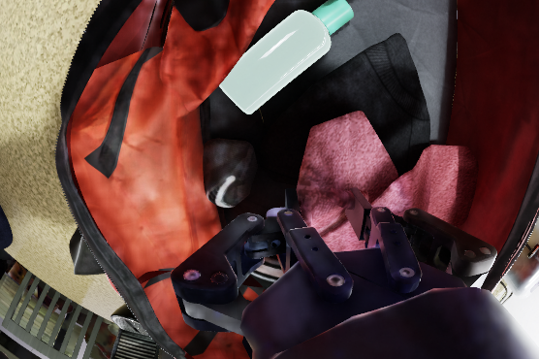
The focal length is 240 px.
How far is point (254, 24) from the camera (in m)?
0.12
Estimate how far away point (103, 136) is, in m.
0.13
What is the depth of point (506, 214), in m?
0.13
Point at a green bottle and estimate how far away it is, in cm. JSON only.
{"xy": [313, 40], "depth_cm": 15.9}
